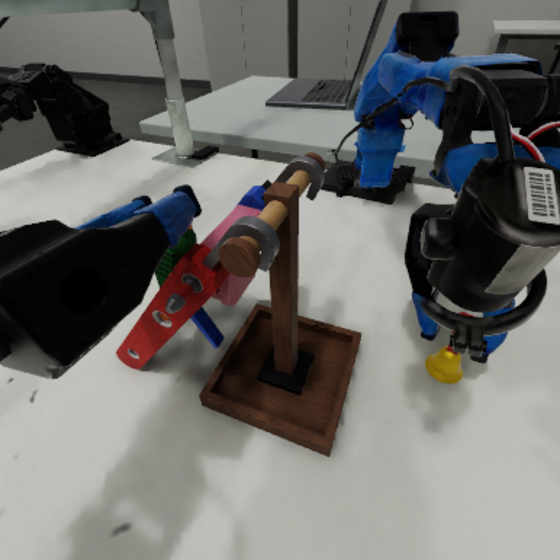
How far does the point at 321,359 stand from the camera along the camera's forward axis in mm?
281

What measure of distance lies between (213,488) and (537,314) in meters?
0.32

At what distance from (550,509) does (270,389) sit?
0.607ft

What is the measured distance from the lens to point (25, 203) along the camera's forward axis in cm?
51.0

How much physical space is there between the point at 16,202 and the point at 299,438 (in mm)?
563

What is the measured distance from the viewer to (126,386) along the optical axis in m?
0.27

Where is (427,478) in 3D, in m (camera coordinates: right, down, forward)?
(0.094, 0.125, 0.220)

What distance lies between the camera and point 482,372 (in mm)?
275

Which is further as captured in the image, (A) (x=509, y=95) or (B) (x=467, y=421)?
(B) (x=467, y=421)

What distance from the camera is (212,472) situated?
22.6cm

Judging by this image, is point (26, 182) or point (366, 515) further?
point (26, 182)

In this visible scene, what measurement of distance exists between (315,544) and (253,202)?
20.4cm

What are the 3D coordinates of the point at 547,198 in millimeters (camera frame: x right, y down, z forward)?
(83, -26, 103)

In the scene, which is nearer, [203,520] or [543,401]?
[203,520]

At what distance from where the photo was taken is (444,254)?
0.414 ft

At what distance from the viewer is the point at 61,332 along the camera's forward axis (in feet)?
0.32

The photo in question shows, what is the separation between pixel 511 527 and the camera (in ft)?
0.66

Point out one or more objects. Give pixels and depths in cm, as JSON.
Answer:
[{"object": "red bar", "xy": [150, 343], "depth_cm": 23.9}, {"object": "perch", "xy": [301, 382], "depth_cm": 26.0}, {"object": "bell", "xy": [440, 361], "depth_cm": 26.5}, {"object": "laptop", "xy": [335, 96], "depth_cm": 88.8}]
